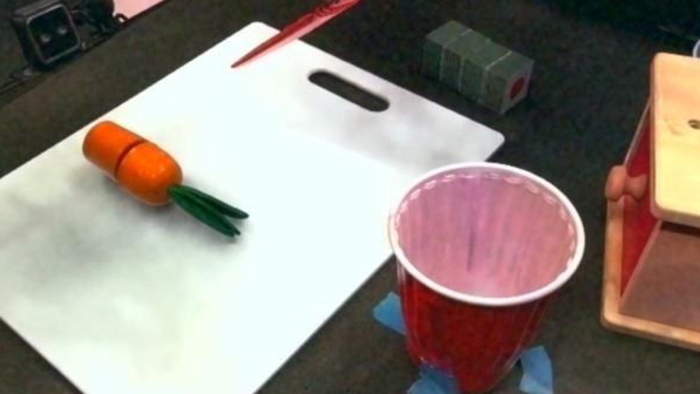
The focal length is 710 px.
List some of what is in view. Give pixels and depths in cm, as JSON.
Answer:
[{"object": "sushi slice", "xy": [468, 85], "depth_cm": 61.6}, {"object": "red plastic cup", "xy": [489, 279], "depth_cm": 44.1}]

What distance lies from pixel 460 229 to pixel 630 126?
0.836 ft

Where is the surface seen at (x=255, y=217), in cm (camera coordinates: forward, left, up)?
(51.0, 6.8, -1.5)

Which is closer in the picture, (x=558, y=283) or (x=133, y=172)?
(x=558, y=283)

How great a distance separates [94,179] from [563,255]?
346 mm

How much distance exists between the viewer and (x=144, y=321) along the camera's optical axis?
44.3 centimetres

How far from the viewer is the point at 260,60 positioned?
2.129 ft

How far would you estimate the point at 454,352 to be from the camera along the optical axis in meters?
0.374

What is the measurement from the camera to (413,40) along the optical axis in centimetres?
68.8

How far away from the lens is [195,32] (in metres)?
0.692

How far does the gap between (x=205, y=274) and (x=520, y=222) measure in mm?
206

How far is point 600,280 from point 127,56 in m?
0.454

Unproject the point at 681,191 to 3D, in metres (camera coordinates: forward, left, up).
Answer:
(0.388, -0.175, 0.003)

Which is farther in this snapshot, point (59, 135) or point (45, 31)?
point (45, 31)

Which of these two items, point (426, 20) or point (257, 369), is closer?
point (257, 369)

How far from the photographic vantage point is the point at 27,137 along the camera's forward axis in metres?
0.575

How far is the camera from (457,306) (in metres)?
0.342

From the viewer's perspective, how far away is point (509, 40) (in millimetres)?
690
